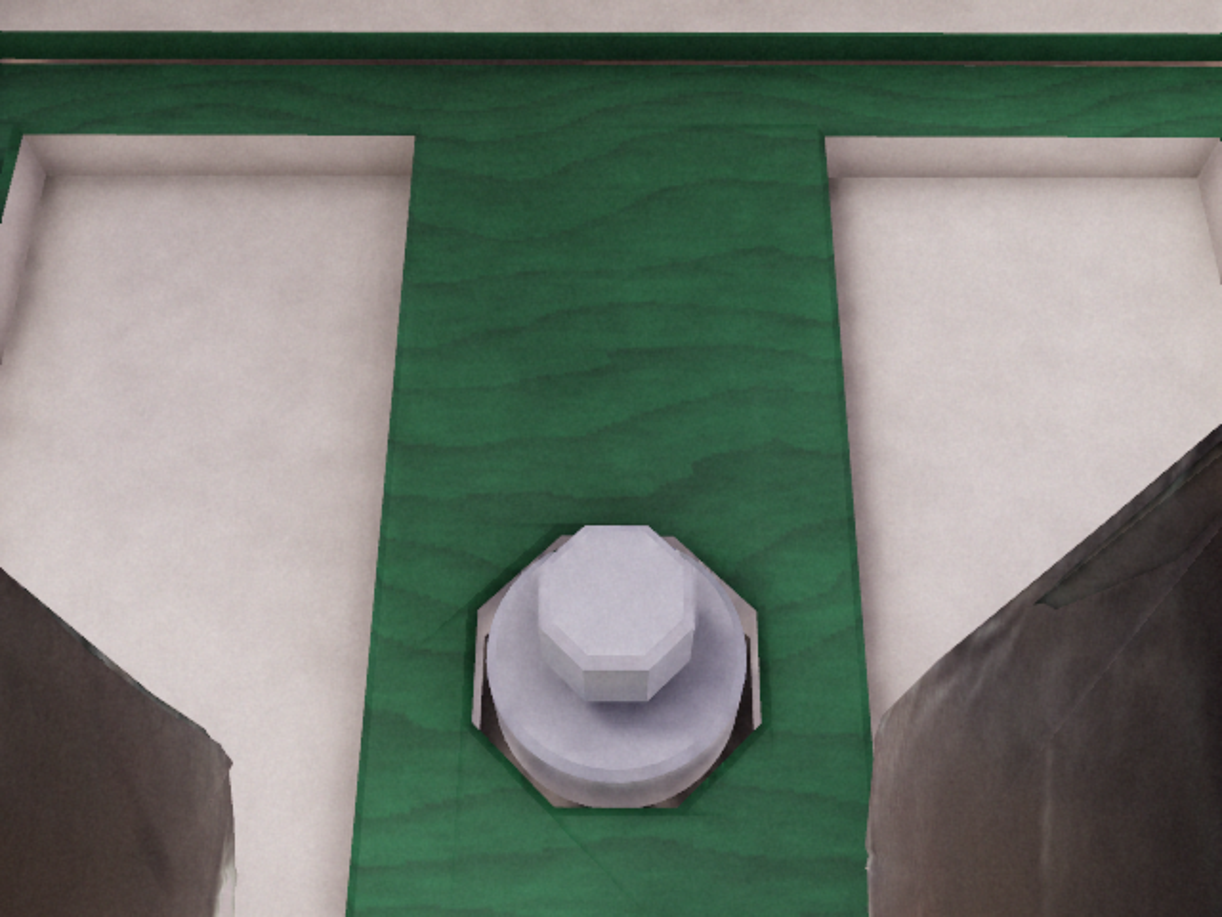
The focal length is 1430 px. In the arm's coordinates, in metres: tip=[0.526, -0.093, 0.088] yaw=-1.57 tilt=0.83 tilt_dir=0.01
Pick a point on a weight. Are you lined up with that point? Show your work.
Weight: pixel (604, 725)
Going straight down, the gripper lands at: (600, 883)
Error right in the picture ≈ 0.000 m
Error up in the picture ≈ 0.015 m
Picture right, in the arm's axes = (cos(yaw), sin(yaw)) = (cos(-1.57), sin(-1.57)) = (0.001, -1.000)
Picture up, in the arm's axes = (-sin(yaw), cos(yaw)) = (1.000, 0.001)
Move = error right * picture right + error up * picture up = 0.000 * (0.001, -1.000) + 0.015 * (1.000, 0.001) = (0.015, 0.000) m
Goal = tip + move = (0.526, -0.093) + (0.015, 0.000) = (0.541, -0.093) m
Length of the move = sqrt(0.015^2 + 0.000^2) = 0.015 m
Lined up (within 0.02 m)? 0.015 < 0.02, so yes
